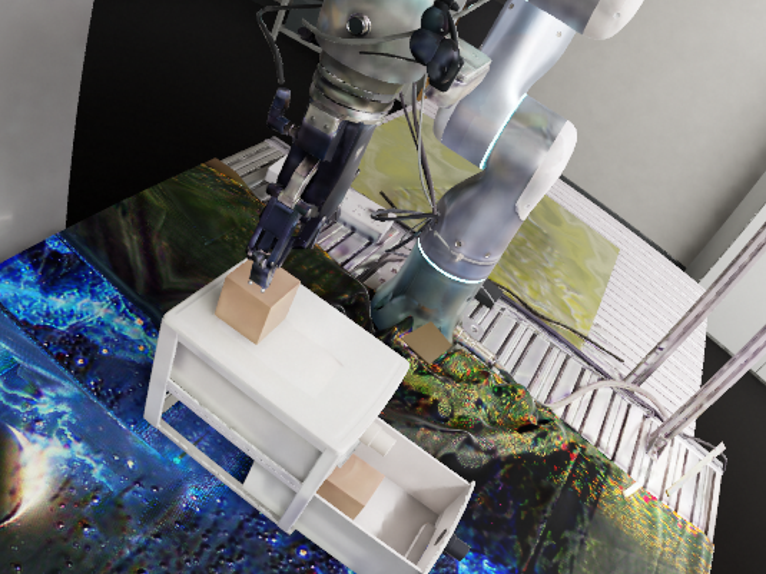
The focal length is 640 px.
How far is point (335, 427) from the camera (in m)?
0.64
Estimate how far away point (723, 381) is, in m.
0.99
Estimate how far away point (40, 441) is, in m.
0.71
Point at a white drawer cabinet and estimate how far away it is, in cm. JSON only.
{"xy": [302, 402], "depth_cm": 64.4}
